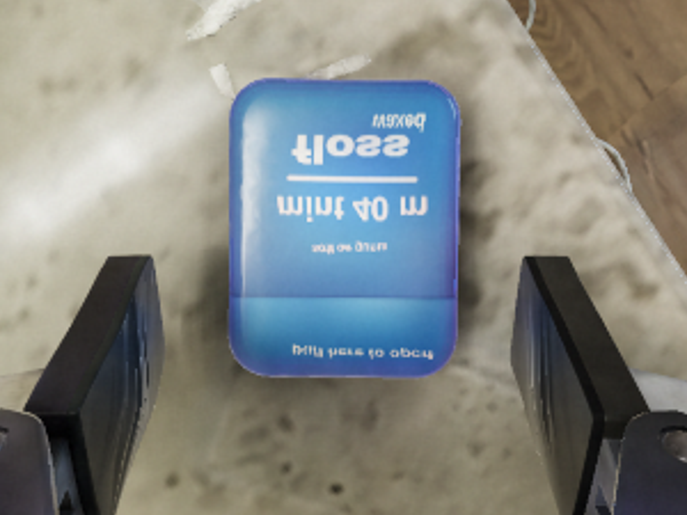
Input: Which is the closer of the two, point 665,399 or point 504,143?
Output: point 665,399
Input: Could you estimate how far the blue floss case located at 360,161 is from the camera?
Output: around 122 mm
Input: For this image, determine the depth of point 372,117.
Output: around 121 mm
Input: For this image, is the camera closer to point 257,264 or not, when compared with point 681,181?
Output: yes
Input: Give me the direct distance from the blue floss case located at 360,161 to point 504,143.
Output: around 33 mm
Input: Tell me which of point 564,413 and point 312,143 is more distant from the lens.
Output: point 312,143
